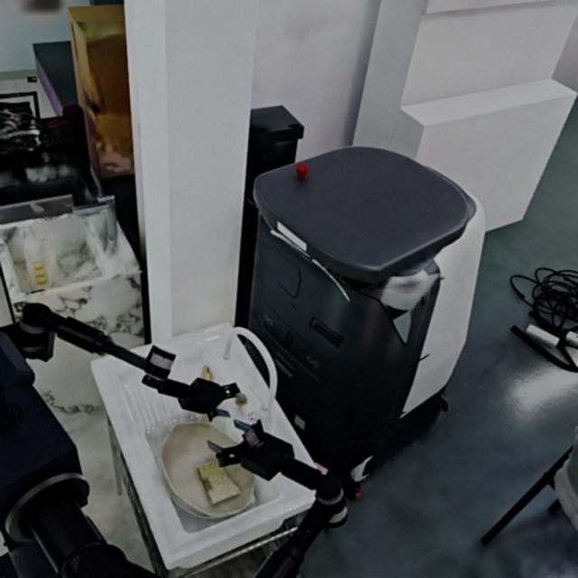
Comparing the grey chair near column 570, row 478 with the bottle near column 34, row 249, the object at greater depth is the bottle.
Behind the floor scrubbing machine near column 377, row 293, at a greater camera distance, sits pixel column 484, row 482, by 0.67 meters.
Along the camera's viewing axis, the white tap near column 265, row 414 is 1.77 meters out.
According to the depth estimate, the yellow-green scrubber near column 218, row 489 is 1.84 meters from the camera.
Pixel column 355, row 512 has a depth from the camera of 2.21 meters.
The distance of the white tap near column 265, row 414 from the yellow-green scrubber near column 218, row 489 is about 0.28 meters.
